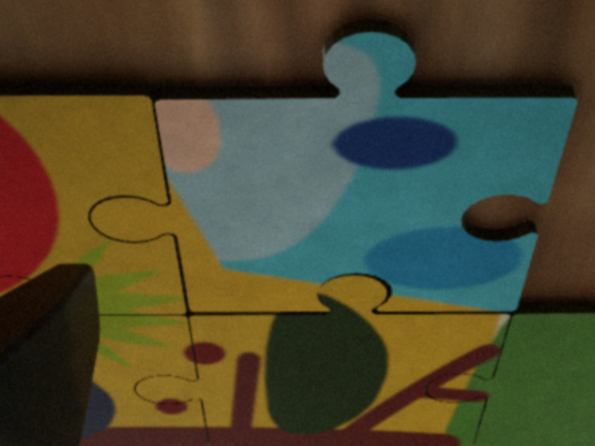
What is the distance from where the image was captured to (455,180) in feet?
0.450

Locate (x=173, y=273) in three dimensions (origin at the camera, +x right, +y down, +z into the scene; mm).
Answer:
(-21, 8, 153)

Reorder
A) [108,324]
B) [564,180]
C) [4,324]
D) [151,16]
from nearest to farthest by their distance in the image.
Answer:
[4,324], [151,16], [564,180], [108,324]

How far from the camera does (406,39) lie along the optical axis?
11.8cm

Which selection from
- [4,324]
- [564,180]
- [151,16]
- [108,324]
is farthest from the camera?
[108,324]

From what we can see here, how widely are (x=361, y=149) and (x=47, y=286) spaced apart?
51 millimetres

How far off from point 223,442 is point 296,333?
4.5 cm

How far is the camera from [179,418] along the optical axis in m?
0.191

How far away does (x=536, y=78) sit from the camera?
127 mm

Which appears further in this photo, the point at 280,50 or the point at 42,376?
the point at 280,50

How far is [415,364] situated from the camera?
0.578 ft

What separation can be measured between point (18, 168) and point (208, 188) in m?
0.028

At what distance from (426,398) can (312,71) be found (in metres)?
0.086

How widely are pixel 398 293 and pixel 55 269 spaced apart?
0.228 ft

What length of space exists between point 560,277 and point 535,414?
0.043m

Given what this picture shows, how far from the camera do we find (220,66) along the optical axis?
12.4cm

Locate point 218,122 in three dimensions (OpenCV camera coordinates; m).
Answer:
(-0.011, -0.014, 0.128)

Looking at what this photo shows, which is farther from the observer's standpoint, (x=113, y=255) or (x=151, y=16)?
(x=113, y=255)

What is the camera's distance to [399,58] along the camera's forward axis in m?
0.119

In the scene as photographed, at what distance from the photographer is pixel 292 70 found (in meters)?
0.125

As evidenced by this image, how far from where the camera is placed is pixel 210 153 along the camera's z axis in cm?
13.2

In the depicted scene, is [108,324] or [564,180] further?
[108,324]

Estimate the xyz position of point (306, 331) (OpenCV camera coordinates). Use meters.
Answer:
(0.002, 0.020, 0.167)
